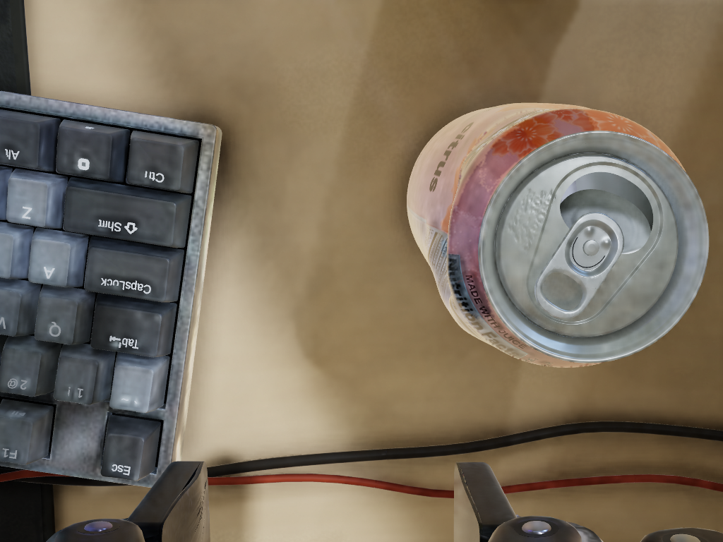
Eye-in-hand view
| TCP to the point at (x=438, y=205) along tool axis | 0.090 meters. |
| closest to claw, the pink soda can or the red mouse cable at (x=260, y=478) | The pink soda can. |
| finger-to-black cable at (x=502, y=442) gap | 0.168 meters. |
